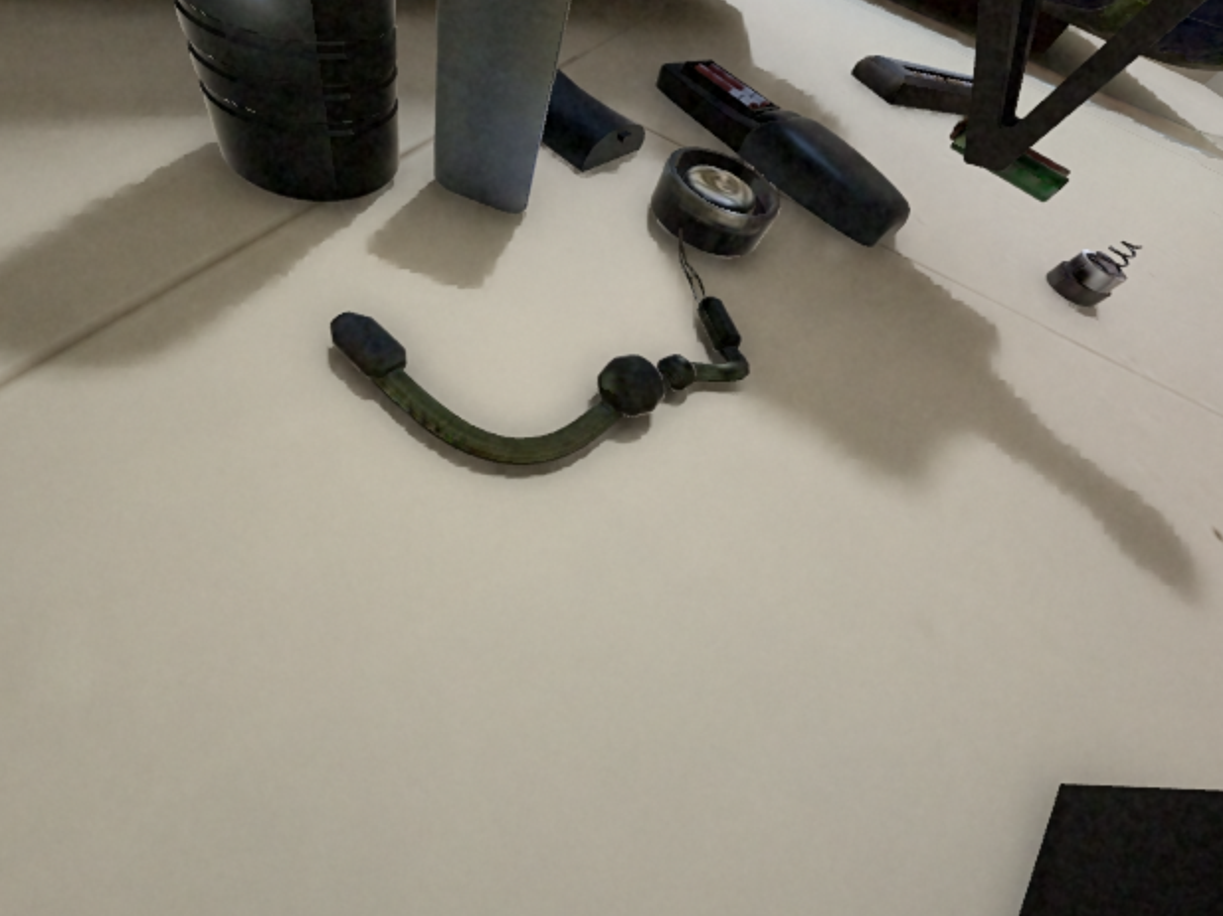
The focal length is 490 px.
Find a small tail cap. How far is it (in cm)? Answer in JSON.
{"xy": [1105, 275], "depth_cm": 24.7}
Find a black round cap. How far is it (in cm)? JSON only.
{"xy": [707, 206], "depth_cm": 17.9}
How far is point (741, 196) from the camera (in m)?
0.192
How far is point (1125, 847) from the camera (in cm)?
8.9
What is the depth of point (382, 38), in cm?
13.6
